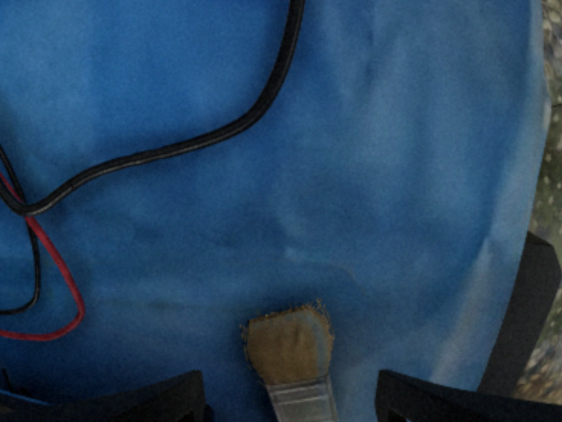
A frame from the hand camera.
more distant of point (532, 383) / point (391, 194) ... point (532, 383)
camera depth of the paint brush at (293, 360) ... 12.3 centimeters
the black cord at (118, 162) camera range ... 10.4 centimeters
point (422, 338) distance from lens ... 13.1 centimeters
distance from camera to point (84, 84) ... 10.7 centimeters
